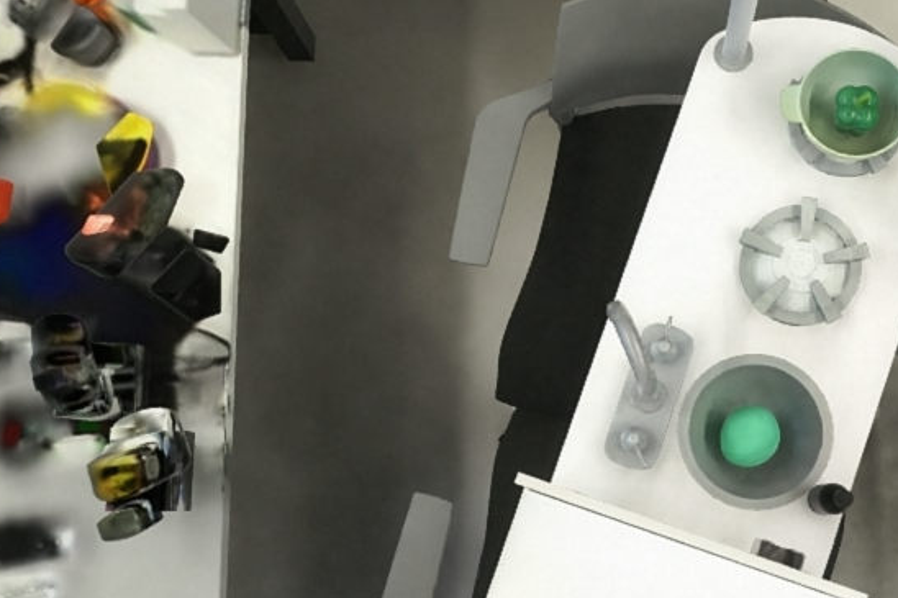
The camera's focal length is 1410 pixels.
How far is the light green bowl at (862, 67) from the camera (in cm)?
148.6
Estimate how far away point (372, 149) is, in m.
2.458
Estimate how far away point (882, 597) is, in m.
2.328
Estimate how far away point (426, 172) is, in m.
2.451
